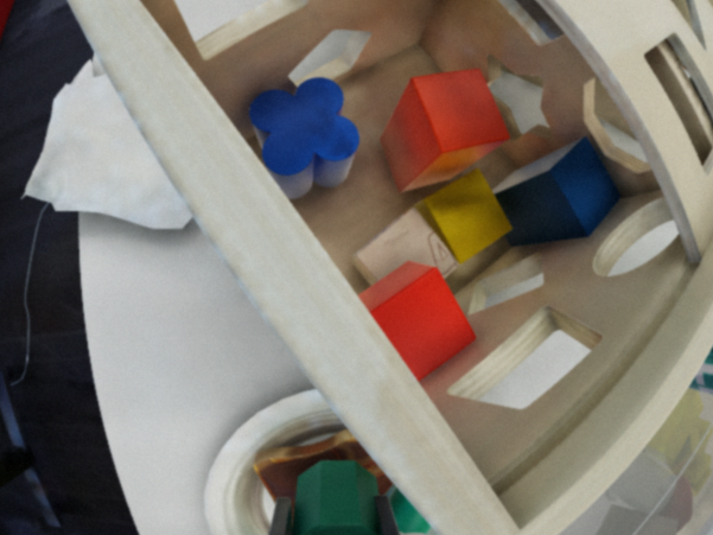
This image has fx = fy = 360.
Between the point at <599, 102> and the green eight sided block near <324, 530>, the one lying at greater depth is the point at <599, 102>.
The camera is separated from the blue clover block near <297, 123> by 5 inches.
In terms of distance to the camera, between the long blue block near <580, 183> and the yellow cube near <470, 207> the larger belongs to the yellow cube.
The camera depth at the red block near <421, 141> is 5 inches.
The vector from the long blue block near <580, 183> to the yellow cube near <470, 207> has a length of 2 inches.
Of the point at <454, 440> and the point at <158, 454>, the camera is closer to the point at <454, 440>.
Looking through the camera, the point at <314, 529> is about 4 inches away.
